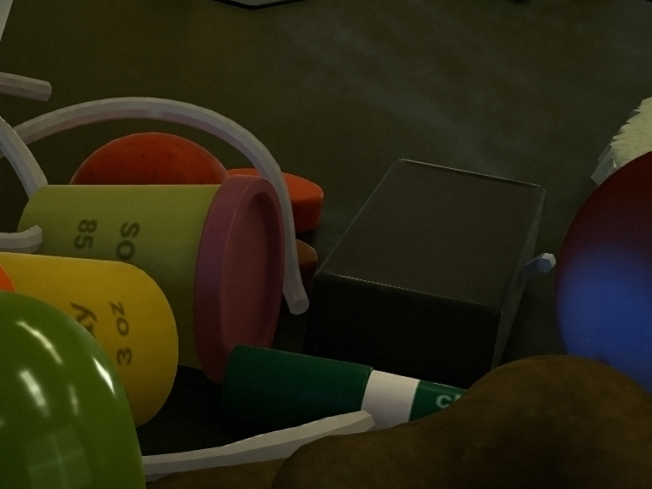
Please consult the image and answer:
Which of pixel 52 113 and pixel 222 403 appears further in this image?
pixel 52 113

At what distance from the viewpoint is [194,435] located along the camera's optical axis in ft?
1.467

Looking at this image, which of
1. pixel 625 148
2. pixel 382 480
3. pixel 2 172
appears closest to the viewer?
pixel 382 480

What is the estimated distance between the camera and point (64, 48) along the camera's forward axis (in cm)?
80.2

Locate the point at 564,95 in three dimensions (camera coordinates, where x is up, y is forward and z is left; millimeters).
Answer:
(64, 862, -103)

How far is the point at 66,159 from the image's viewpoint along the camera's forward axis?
0.647 metres

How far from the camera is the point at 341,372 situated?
448 millimetres

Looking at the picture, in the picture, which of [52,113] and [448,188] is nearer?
[52,113]

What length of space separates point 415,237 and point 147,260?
0.303ft

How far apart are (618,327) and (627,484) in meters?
0.074

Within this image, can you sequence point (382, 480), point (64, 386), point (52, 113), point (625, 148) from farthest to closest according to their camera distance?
point (625, 148)
point (52, 113)
point (382, 480)
point (64, 386)

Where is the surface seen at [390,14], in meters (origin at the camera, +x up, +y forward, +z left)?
(0.113, 0.984, -0.032)

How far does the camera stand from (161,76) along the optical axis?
78.1cm

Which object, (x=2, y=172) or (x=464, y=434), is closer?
(x=464, y=434)

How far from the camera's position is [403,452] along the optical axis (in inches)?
14.88

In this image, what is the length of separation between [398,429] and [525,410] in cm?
2.8

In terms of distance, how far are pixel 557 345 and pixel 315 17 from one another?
43.2 cm

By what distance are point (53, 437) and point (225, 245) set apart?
13.7cm

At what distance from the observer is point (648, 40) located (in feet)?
3.364

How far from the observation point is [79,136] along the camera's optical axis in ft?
2.221

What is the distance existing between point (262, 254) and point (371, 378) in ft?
0.186

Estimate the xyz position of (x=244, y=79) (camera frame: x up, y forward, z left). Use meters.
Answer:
(0.066, 0.798, 0.033)

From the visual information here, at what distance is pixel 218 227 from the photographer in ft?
1.487
